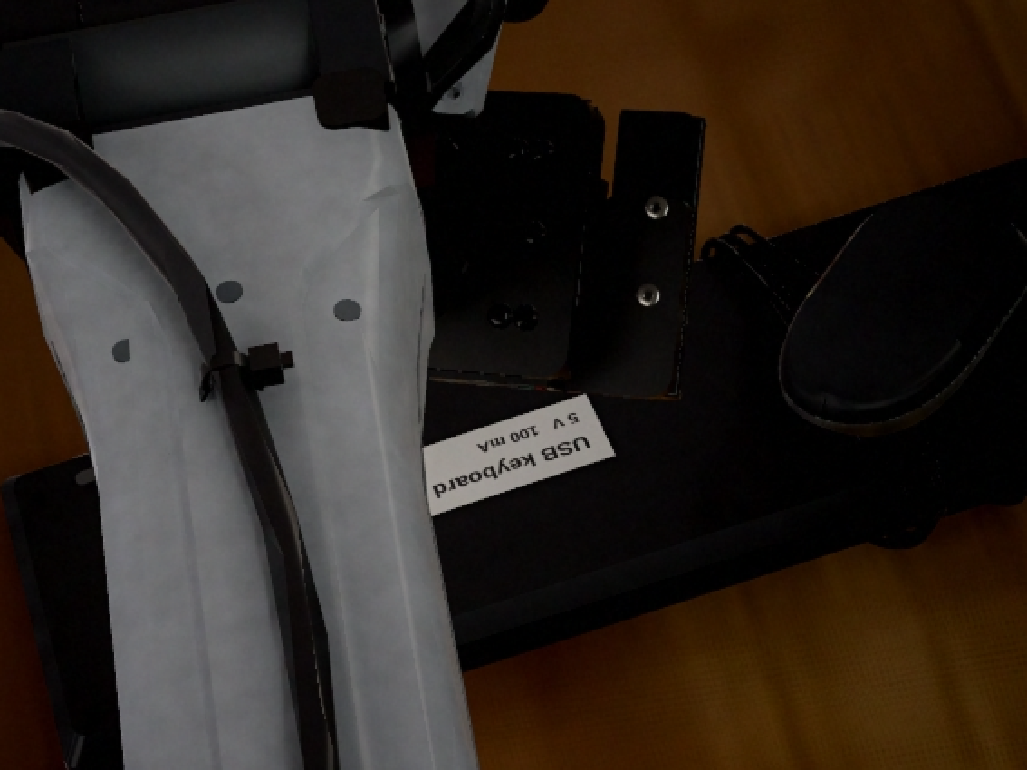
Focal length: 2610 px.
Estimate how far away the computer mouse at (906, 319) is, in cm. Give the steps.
Actual span: about 6.0 cm
Edge pixels: (831, 264), (973, 369)
Span in the image = sqrt((973 - 831)^2 + (369 - 264)^2) = 177 px
Distance = focal length * actual span / span in the image = 2610 * 6.0 / 177 = 88.5 cm
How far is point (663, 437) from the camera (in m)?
0.866
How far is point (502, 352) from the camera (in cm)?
59.4
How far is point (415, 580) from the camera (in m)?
0.360
